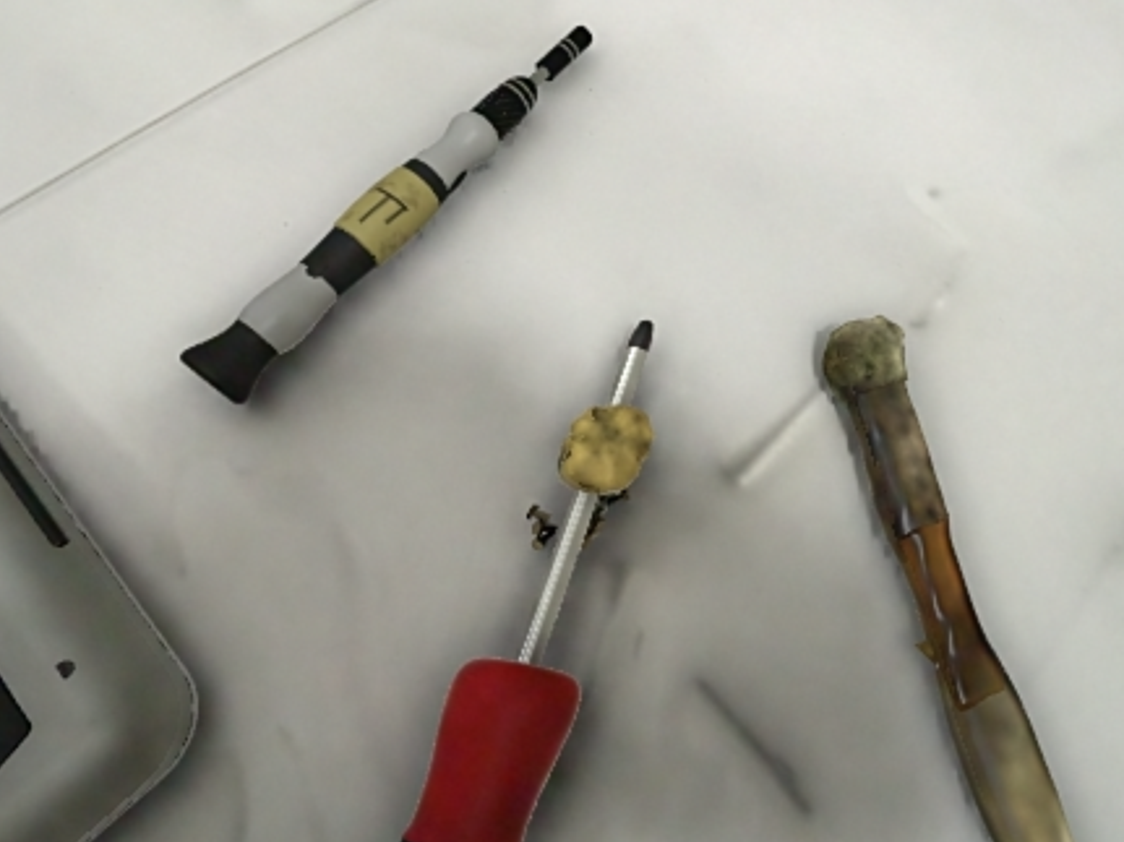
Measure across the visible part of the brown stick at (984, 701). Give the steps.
Real size ≈ 1.7 cm
Edge pixels: (944, 715), (1017, 690)
Apparent size = sqrt((1017 - 944)^2 + (715 - 690)^2) = 77 px
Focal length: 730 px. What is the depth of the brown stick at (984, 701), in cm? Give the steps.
Distance from the camera = focal length * real size / apparent size = 730 * 1.7 / 77 = 16.1 cm
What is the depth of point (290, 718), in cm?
14.8
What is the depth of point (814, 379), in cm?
19.4
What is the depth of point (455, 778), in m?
0.130
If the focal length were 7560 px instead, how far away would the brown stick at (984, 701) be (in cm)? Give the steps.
Distance from the camera = focal length * real size / apparent size = 7560 * 1.7 / 77 = 166.9 cm
